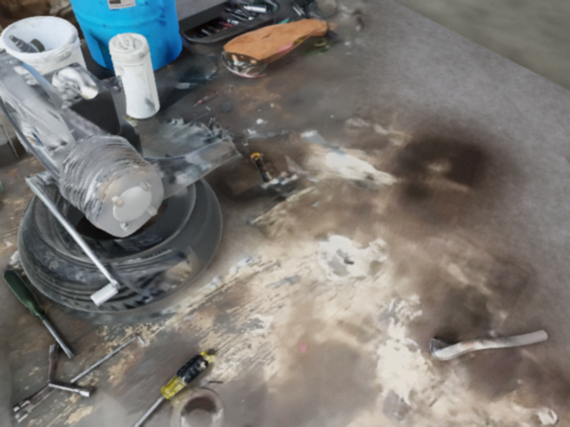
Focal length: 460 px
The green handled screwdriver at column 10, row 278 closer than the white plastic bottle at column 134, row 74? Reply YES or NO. YES
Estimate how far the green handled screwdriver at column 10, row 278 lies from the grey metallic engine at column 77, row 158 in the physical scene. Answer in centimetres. About 38.4 centimeters
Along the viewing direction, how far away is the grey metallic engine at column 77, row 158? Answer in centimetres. About 71.5 centimeters
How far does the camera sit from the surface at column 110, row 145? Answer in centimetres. About 73.5 centimeters
